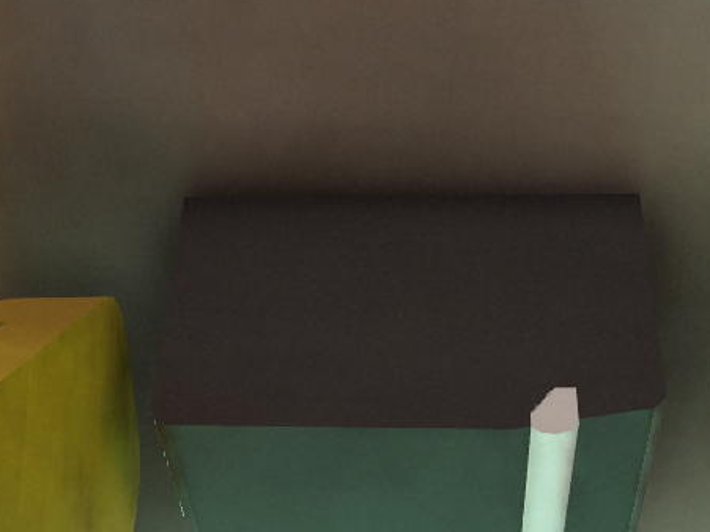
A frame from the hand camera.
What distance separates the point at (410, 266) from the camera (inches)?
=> I'd estimate 3.0 inches.
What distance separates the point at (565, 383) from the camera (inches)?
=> I'd estimate 2.8 inches.
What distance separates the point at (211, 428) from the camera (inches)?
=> I'd estimate 2.8 inches.
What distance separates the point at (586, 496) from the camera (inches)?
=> I'd estimate 3.0 inches.
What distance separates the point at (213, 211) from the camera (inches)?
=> I'd estimate 3.2 inches.
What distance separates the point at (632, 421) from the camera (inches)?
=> I'd estimate 2.8 inches.
